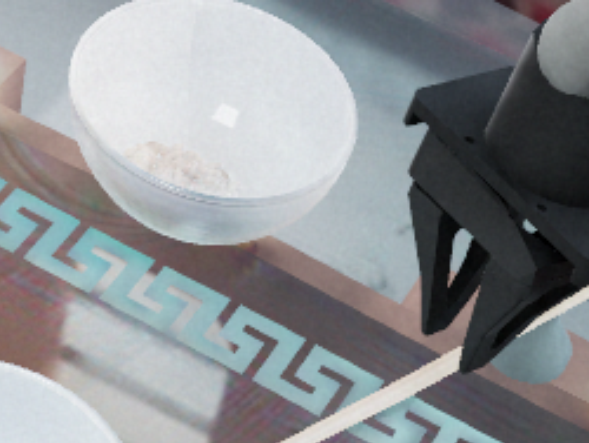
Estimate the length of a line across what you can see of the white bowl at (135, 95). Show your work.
Physical span ≈ 11.9 cm
Opposite edges: (73, 122), (358, 122)
Apparent span = 358 - 73 = 285 px
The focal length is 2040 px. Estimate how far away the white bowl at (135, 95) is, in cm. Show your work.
Distance = focal length × physical span / apparent span = 2040 × 11.9 / 285 = 85.2 cm
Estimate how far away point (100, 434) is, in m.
0.718
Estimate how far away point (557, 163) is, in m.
0.744
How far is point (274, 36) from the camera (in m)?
0.879
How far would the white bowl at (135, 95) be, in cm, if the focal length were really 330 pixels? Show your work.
Distance = focal length × physical span / apparent span = 330 × 11.9 / 285 = 13.8 cm
